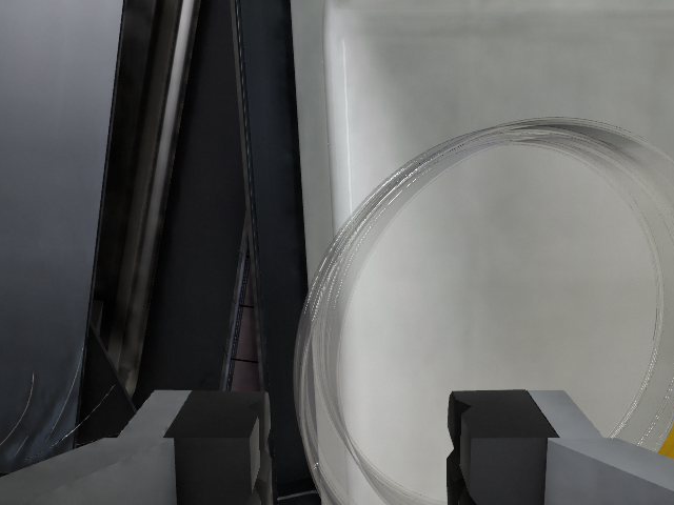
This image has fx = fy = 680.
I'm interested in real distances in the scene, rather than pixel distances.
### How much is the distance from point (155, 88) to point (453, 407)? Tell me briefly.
Just about 0.291 m.

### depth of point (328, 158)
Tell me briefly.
Close to 0.147 m.

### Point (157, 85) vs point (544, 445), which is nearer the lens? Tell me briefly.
Closer: point (544, 445)

